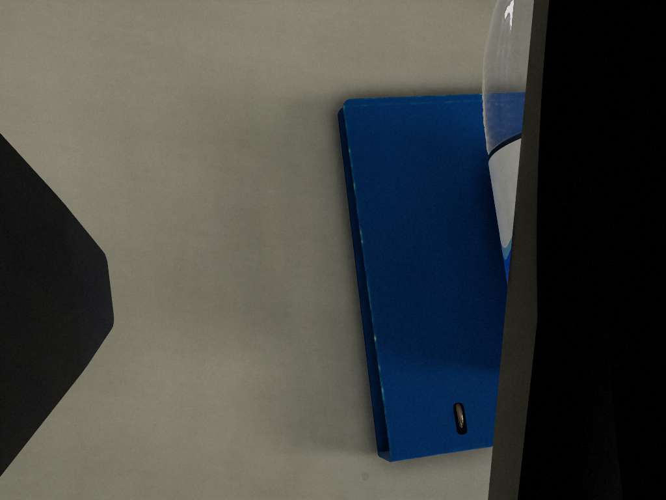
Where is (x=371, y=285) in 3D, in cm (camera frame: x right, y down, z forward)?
(1.6, 1.5, 28.8)

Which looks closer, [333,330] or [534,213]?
[534,213]

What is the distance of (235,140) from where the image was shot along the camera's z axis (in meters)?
0.305

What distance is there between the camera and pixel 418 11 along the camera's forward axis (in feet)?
1.092

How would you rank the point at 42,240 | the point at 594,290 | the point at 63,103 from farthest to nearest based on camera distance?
the point at 63,103 > the point at 42,240 > the point at 594,290

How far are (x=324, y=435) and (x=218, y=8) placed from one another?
0.193 meters

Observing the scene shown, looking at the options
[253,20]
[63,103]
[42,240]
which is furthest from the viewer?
[253,20]

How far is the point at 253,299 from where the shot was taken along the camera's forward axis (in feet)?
0.970

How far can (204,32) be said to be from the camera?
0.311 meters

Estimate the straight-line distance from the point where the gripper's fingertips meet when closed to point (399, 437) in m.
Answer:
0.184

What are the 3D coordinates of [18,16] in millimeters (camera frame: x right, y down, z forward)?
(-133, -99, 296)

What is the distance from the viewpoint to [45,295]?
0.083 m

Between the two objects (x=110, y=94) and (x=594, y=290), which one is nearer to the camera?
(x=594, y=290)

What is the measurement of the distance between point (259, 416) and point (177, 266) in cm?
7.1

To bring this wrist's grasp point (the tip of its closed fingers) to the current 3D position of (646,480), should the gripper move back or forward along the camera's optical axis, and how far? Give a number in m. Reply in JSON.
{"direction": "back", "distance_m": 0.084}

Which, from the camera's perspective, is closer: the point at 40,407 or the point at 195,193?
the point at 40,407

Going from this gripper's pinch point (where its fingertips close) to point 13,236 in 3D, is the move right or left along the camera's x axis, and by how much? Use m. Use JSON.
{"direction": "left", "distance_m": 0.038}

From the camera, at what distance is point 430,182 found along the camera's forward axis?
30.3cm

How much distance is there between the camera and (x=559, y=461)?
1.9 centimetres

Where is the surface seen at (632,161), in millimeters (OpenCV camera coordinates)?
(8, -2, 19)

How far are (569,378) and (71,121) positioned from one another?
30.4 cm

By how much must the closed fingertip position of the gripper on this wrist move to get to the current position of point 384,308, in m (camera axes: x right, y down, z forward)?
(0.018, 0.018, 0.180)

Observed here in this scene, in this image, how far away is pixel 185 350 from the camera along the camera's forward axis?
28.7cm

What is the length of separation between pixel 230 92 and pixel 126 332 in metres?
0.113

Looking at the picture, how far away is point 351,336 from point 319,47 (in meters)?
0.132

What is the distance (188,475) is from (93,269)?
0.664ft

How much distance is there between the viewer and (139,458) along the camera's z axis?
27.7cm
